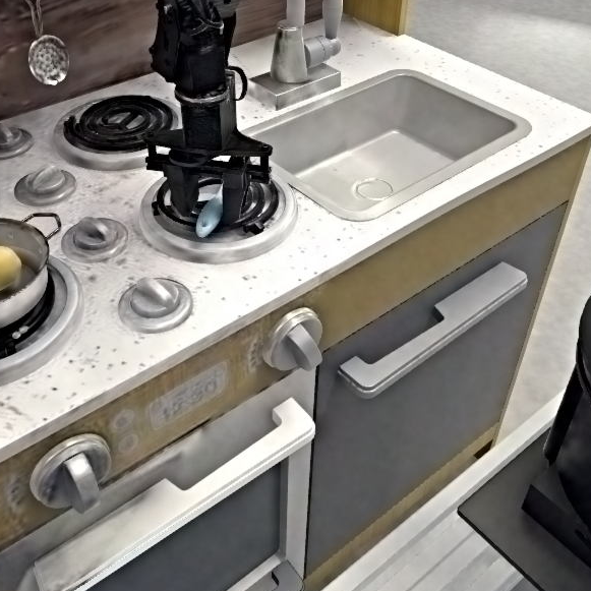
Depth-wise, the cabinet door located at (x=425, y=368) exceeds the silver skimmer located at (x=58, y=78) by 126 mm.
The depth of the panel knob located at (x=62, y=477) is 468 mm.
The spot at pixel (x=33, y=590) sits 537 mm from the camera.
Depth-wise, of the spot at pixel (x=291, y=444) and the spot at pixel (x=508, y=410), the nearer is the spot at pixel (x=291, y=444).
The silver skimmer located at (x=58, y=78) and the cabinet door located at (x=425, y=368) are 486 mm apart.
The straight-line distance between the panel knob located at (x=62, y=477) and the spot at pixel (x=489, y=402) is 672 mm.
